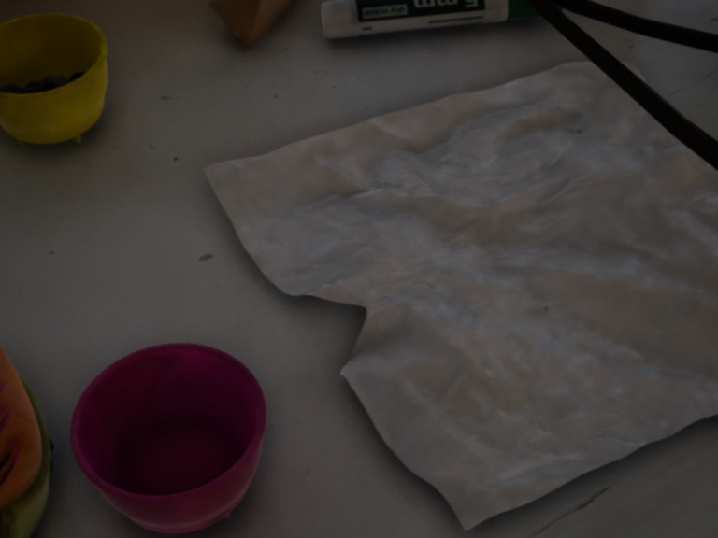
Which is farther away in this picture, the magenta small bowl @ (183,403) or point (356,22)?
point (356,22)
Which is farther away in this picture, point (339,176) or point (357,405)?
point (339,176)
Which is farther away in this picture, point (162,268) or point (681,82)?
point (681,82)
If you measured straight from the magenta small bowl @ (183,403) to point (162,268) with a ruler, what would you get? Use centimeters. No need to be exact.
8 cm
